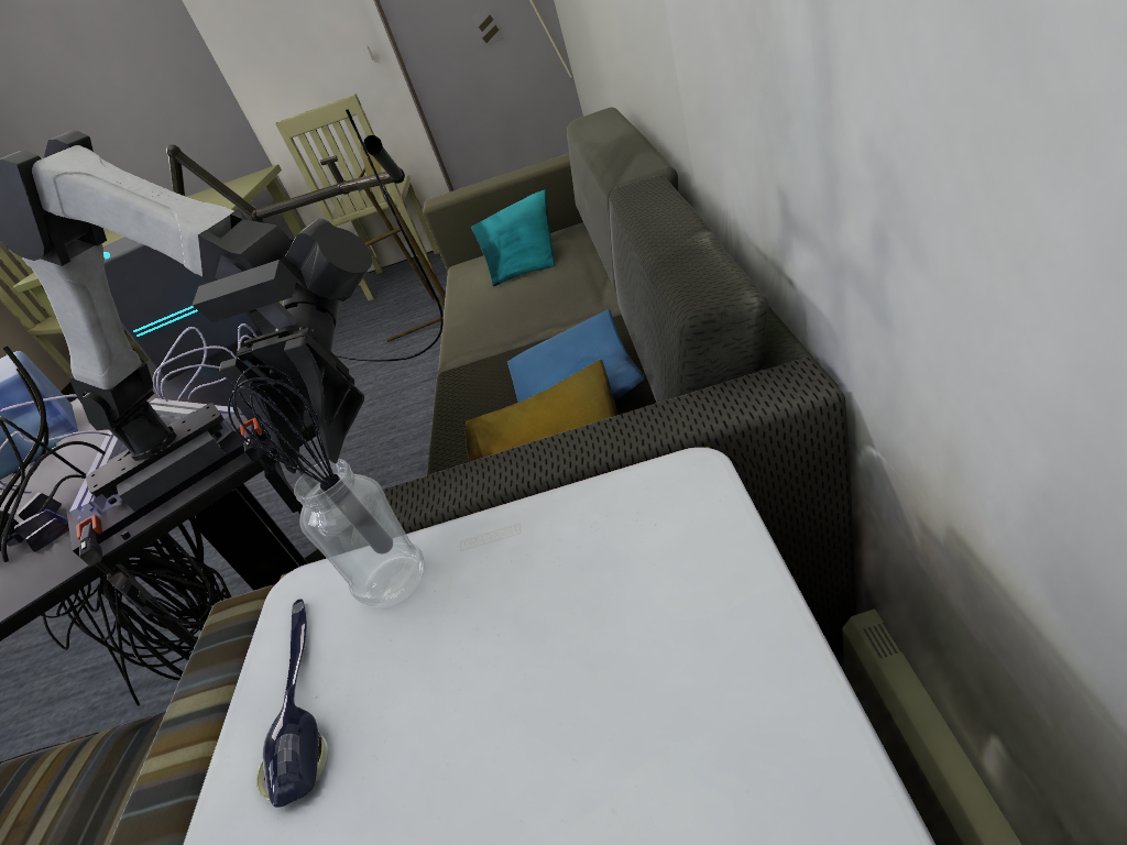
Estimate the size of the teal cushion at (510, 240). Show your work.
Real size ≈ 22.3 cm
Endpoints: (482, 250), (550, 228)
Size in pixels = √((550 − 482)² + (250 − 228)²) = 71 px
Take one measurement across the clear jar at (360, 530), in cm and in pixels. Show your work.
Real size ≈ 8.4 cm
Endpoints: (326, 557), (391, 507)
Size in pixels = √((391 − 326)² + (557 − 507)²) = 82 px
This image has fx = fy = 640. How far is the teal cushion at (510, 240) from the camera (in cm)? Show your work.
Depth = focal length × real size ÷ size in pixels = 640 × 22.3 ÷ 71 = 201.0 cm
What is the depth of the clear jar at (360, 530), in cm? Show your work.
Depth = focal length × real size ÷ size in pixels = 640 × 8.4 ÷ 82 = 65.6 cm
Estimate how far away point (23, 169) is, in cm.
62.8
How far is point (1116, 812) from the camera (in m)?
0.556
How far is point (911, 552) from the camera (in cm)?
83.0
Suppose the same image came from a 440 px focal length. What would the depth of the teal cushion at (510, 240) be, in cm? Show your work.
Depth = focal length × real size ÷ size in pixels = 440 × 22.3 ÷ 71 = 138.2 cm
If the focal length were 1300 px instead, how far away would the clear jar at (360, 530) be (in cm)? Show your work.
Depth = focal length × real size ÷ size in pixels = 1300 × 8.4 ÷ 82 = 133.2 cm
